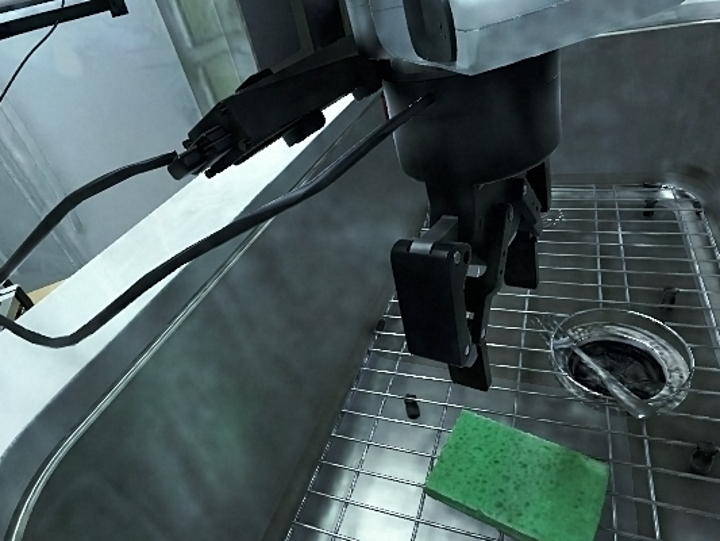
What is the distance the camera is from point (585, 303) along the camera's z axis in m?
0.54

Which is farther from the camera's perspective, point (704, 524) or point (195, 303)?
point (704, 524)

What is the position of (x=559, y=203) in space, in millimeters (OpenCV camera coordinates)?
(302, -101, 700)

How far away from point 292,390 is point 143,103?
1.40 m

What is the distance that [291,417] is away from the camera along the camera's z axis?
0.39 metres

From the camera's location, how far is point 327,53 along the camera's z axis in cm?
21.9

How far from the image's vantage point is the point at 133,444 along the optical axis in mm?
254

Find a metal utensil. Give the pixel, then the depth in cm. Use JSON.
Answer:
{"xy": [624, 395], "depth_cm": 39.7}

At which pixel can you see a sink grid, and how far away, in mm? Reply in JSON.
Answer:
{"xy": [709, 452], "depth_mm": 349}

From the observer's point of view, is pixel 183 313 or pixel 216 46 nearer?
pixel 183 313

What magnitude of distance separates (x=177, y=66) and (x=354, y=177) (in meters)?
1.38

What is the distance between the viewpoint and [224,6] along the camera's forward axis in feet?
5.43

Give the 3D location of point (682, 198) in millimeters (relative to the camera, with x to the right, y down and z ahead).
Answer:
(443, -99, 635)

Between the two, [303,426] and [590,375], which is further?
[590,375]

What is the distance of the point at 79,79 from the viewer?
126.8cm

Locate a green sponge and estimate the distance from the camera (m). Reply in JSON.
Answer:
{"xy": [557, 478], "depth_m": 0.340}

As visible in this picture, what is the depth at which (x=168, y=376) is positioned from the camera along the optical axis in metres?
0.28

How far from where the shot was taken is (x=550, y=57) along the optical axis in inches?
6.91

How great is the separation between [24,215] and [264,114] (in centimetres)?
141.9

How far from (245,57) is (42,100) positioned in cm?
80.0
